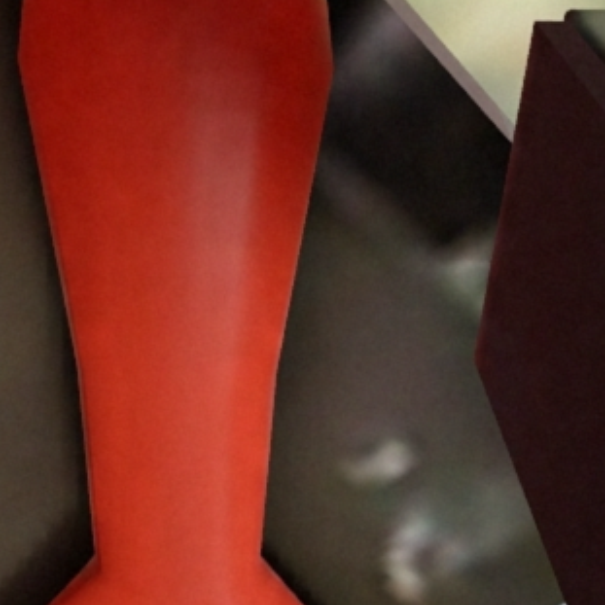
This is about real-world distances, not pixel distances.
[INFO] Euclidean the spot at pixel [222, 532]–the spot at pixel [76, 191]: 1.2 inches
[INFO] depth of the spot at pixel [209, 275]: 3.0 inches
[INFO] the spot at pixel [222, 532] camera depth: 3.6 inches
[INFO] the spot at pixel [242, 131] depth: 2.8 inches
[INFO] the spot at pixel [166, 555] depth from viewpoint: 3.6 inches
